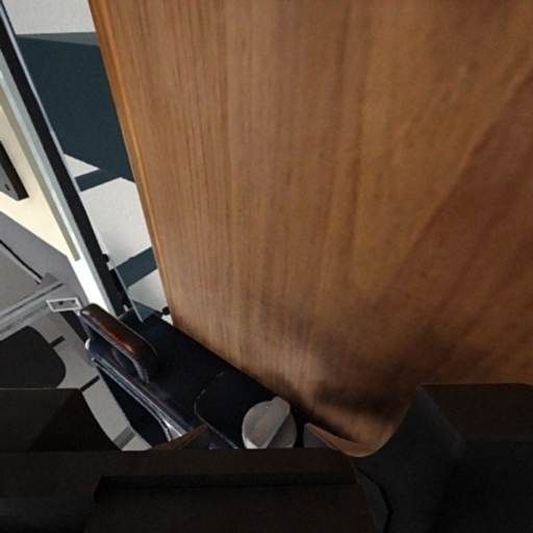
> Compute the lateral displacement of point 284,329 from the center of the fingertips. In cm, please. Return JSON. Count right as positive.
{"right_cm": 1.3}
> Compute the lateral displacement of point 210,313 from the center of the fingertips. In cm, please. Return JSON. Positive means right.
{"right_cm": -2.6}
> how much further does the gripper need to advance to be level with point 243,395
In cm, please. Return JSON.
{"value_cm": 2.8}
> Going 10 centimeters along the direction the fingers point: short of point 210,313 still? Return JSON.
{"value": false}
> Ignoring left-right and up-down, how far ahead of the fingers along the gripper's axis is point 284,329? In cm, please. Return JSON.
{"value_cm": 1.4}
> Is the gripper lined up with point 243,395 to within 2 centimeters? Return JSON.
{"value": true}
